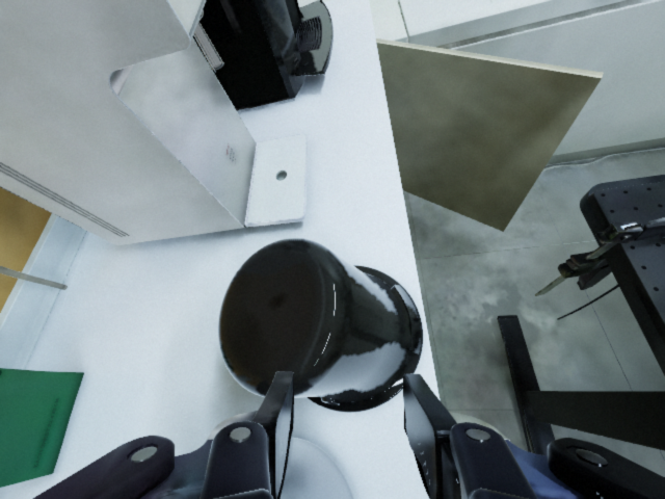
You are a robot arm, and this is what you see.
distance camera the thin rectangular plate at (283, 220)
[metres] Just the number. 0.408
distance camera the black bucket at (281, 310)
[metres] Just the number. 0.211
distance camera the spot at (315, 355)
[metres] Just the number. 0.187
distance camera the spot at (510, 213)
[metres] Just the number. 0.973
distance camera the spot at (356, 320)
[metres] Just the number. 0.207
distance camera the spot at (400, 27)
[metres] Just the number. 0.821
